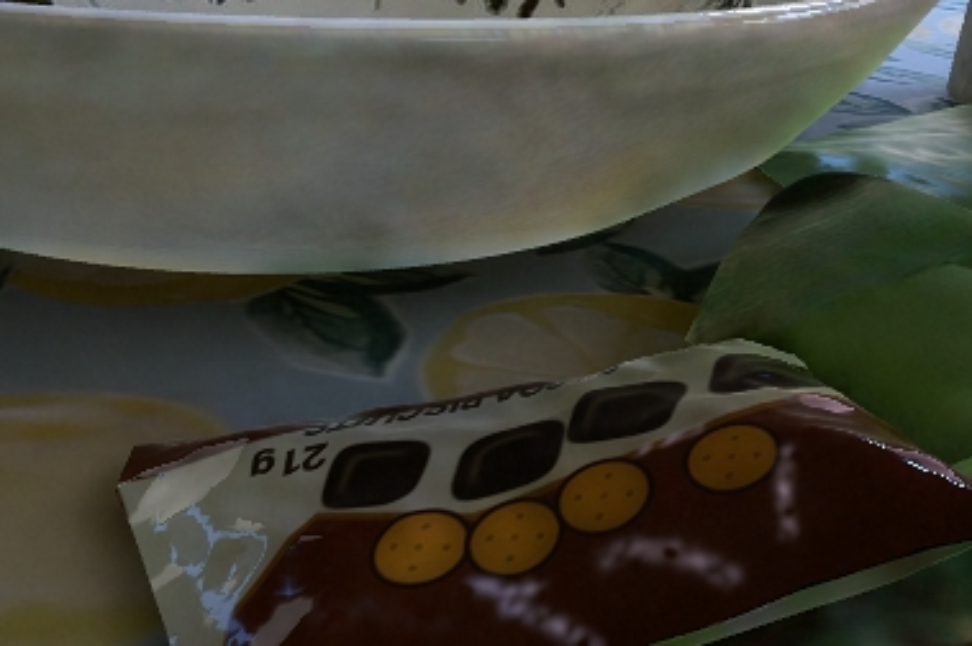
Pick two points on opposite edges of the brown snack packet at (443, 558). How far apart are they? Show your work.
Actual size: about 9.8 cm
Endpoints: (159, 609), (953, 467)
Apparent size = sqrt((953 - 159)^2 + (609 - 467)^2) = 807 px
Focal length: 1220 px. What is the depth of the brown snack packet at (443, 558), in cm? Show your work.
Depth = focal length * actual size / apparent size = 1220 * 9.8 / 807 = 14.8 cm
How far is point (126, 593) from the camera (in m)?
0.160
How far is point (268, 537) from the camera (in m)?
0.152
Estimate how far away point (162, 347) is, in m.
0.225
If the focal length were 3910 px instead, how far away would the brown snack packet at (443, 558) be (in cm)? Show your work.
Depth = focal length * actual size / apparent size = 3910 * 9.8 / 807 = 47.5 cm
